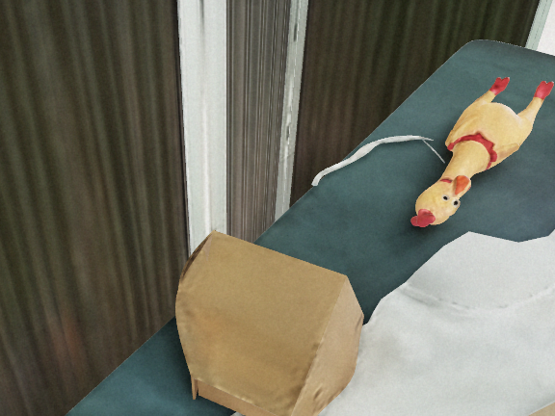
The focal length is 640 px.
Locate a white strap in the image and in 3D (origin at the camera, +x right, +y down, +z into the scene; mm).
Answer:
(333, 168), at (66, -46, 747)

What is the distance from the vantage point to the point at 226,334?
19.45 inches

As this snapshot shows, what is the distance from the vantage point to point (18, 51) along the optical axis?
62.1cm

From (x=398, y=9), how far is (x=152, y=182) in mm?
727

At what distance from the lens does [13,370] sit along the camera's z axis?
778 mm

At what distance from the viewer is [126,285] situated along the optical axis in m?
0.926

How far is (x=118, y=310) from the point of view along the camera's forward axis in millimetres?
932

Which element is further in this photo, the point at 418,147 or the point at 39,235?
the point at 418,147

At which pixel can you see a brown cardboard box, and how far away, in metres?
(307, 317), 0.494 metres

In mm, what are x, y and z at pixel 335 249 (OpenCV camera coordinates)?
(58, 42, 640)

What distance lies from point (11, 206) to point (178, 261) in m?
0.383

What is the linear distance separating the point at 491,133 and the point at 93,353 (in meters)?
0.614

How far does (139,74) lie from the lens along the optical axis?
78.7 centimetres

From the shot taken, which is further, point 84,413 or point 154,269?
point 154,269

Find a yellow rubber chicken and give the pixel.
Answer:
[477,139]

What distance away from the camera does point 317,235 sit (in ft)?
2.154

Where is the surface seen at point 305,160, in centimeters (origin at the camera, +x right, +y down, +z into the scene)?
(7.0, -11.7, 157.8)

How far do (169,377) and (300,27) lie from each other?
1.007 meters

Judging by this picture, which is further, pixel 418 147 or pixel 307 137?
pixel 307 137

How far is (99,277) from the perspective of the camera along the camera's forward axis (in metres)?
0.863
